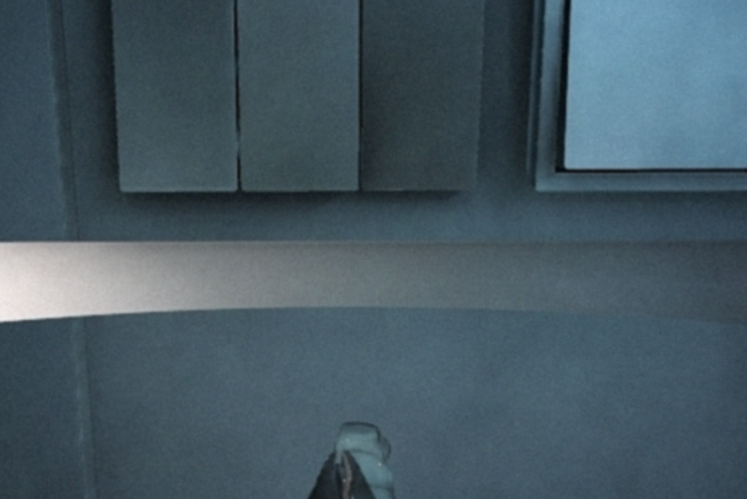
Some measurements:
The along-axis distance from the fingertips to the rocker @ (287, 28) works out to 4.6 inches.
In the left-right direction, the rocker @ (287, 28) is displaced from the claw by 0.5 inches left.
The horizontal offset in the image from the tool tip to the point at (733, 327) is 4.0 inches right.
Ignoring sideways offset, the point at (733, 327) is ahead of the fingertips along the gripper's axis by 3.8 inches.
